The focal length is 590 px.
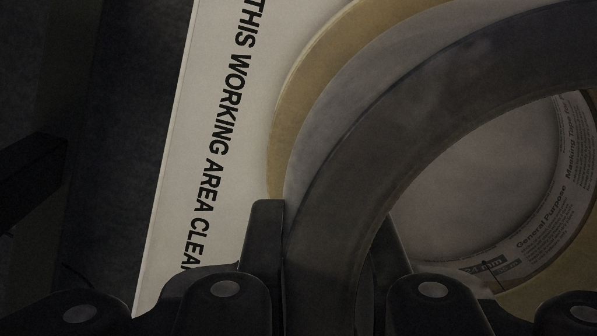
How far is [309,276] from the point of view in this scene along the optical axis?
9.5cm

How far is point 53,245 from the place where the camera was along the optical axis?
911 millimetres

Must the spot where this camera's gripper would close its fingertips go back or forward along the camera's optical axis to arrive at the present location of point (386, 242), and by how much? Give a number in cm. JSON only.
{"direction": "back", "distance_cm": 2.6}

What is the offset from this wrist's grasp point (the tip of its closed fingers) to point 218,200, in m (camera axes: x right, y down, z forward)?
(-0.031, -0.005, 0.075)

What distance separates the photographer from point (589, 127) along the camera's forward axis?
172mm

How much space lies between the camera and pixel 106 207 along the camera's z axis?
0.988 m

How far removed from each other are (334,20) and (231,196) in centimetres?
7.2

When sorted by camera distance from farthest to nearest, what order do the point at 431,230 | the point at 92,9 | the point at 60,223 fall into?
the point at 60,223
the point at 92,9
the point at 431,230

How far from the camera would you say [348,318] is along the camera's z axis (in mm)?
98

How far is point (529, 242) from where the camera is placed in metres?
0.194

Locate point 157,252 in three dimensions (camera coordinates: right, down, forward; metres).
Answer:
(-0.050, 0.030, 0.207)

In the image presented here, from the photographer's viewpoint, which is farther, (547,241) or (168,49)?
(168,49)

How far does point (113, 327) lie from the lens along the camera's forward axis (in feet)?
0.239

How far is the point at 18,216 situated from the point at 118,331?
74.8 cm

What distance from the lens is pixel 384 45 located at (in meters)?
0.117

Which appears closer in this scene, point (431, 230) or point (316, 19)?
point (316, 19)

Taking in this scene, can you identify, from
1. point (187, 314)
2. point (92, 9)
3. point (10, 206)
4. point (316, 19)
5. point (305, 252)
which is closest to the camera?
point (187, 314)

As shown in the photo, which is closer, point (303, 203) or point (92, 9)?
point (303, 203)

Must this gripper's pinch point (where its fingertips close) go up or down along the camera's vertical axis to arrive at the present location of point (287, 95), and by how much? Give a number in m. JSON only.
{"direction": "up", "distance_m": 0.037}

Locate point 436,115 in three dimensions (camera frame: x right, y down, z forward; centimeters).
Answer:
(2.1, -0.8, 8.8)

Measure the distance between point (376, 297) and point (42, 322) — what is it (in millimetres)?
47

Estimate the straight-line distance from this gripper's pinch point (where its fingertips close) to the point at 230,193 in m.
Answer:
0.079

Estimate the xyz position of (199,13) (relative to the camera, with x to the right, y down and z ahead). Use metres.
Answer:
(-0.031, -0.048, 0.183)

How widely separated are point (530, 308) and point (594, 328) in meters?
0.123

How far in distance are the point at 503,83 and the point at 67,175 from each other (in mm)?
878

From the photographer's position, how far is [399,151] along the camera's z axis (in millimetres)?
89

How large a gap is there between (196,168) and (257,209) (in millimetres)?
86
